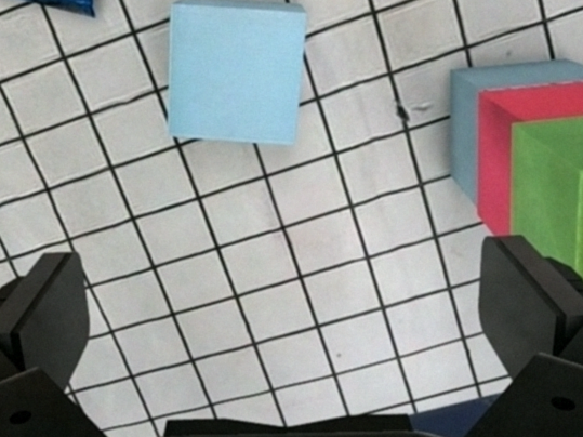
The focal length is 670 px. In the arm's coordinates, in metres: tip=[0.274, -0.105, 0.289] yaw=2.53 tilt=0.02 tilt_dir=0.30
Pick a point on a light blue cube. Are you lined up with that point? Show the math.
Light blue cube: pixel (252, 52)
Spot straight below the gripper: (276, 91)
Gap right in the image ≈ -0.011 m
Gap up in the image ≈ 0.021 m
Image right, in the arm's axes = (cos(yaw), sin(yaw)) = (cos(2.53), sin(2.53)) = (-0.819, 0.574)
Image up, in the arm's axes = (-sin(yaw), cos(yaw)) = (-0.574, -0.819)
Move = gap right * image right + gap up * image up = -0.011 * (-0.819, 0.574) + 0.021 * (-0.574, -0.819) = (-0.003, -0.024) m
Target = tip + move = (0.274, -0.105) + (-0.003, -0.024) = (0.271, -0.129) m
Length of the move = sqrt((-0.003)^2 + (-0.024)^2) = 0.024 m
Lined up (within 0.02 m)? 0.024 >= 0.02, so no
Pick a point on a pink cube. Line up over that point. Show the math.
Pink cube: pixel (494, 212)
Spot straight below the gripper: (276, 91)
Gap right in the image ≈ 0.109 m
Gap up in the image ≈ -0.062 m
Image right, in the arm's axes = (cos(yaw), sin(yaw)) = (cos(2.53), sin(2.53)) = (-0.819, 0.574)
Image up, in the arm's axes = (-sin(yaw), cos(yaw)) = (-0.574, -0.819)
Move = gap right * image right + gap up * image up = 0.109 * (-0.819, 0.574) + (-0.062) * (-0.574, -0.819) = (-0.054, 0.113) m
Target = tip + move = (0.274, -0.105) + (-0.054, 0.113) = (0.220, 0.008) m
Length of the move = sqrt((-0.054)^2 + 0.113^2) = 0.125 m
Already lined up (within 0.02 m)? 0.125 >= 0.02, so no
